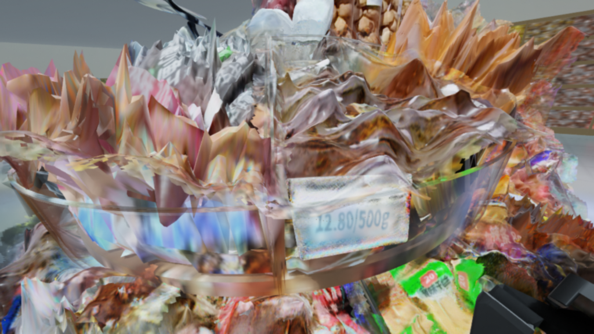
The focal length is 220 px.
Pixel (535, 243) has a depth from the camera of 299 mm.
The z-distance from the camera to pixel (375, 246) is 150 mm.
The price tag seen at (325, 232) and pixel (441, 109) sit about 167 mm from each other.
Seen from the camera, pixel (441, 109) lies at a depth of 211 mm.
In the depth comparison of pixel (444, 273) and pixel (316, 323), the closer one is pixel (316, 323).
